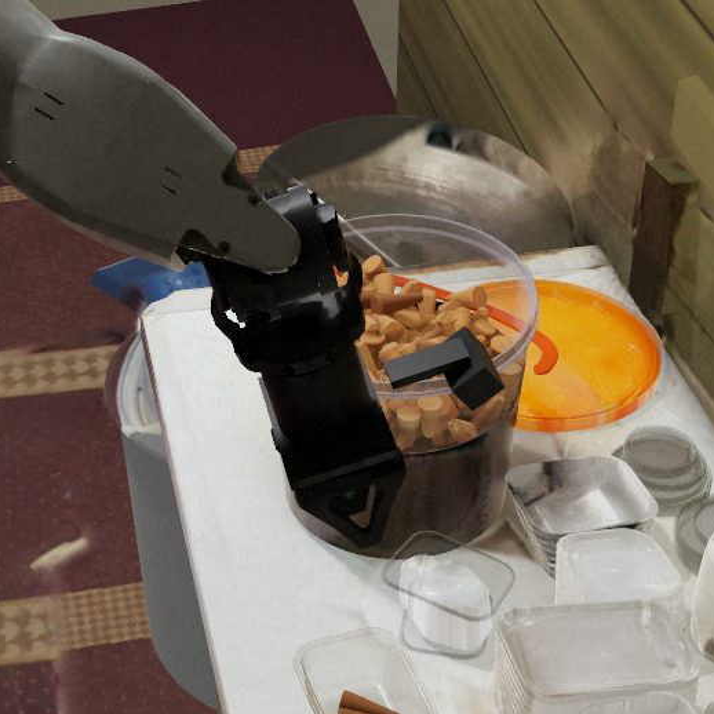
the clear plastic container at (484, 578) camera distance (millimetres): 1141
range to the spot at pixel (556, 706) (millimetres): 1019
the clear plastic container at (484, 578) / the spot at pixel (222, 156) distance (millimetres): 419
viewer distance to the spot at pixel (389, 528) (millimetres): 1186
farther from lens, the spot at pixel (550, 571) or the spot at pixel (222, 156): spot at pixel (550, 571)
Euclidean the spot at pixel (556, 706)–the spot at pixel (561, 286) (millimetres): 560
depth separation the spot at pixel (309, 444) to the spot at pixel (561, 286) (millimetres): 549
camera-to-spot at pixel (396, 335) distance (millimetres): 1196
